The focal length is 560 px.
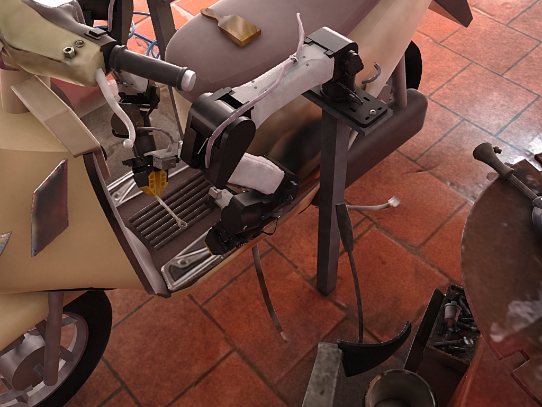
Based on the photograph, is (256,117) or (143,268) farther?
(143,268)

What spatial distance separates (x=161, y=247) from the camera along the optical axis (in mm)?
1415

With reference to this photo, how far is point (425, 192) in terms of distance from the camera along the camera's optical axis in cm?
190.8

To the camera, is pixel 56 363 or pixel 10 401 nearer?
pixel 56 363

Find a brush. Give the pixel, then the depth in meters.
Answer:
(236,28), 1.195 meters

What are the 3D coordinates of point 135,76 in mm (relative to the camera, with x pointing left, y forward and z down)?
(301, 1258, -282)

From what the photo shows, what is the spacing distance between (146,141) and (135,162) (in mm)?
58

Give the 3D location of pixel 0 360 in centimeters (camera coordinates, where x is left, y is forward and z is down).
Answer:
(62.8, 131.2, 36.4)

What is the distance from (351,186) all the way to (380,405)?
3.114ft

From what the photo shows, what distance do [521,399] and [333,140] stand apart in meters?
0.585

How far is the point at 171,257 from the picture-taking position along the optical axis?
4.597 ft

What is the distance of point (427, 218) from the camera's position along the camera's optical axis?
6.046 feet

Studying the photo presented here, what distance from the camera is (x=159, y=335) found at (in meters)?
1.635

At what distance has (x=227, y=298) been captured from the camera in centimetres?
169.7

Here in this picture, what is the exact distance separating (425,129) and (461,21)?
1.384 feet

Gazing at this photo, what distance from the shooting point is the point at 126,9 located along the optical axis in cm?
112.3

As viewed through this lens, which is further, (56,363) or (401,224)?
(401,224)

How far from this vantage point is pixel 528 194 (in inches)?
36.23
